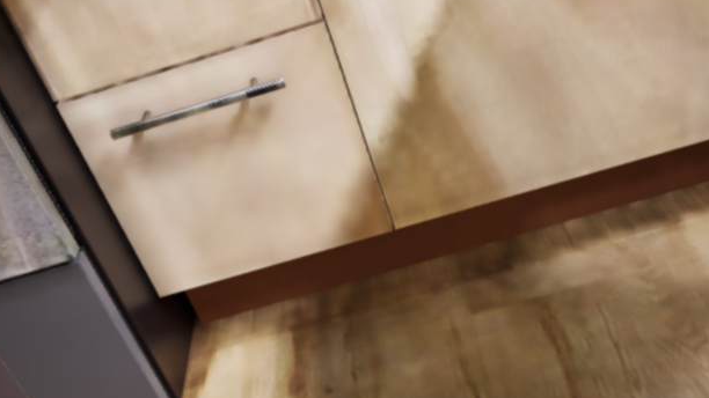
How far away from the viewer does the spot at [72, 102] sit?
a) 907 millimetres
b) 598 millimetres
a) 907 millimetres
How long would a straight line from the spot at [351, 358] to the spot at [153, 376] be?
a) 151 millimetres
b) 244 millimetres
b) 244 millimetres
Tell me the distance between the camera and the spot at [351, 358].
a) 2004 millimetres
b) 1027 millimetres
b) 1027 millimetres
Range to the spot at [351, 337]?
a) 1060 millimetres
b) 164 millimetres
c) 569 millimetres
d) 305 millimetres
a) 1060 millimetres
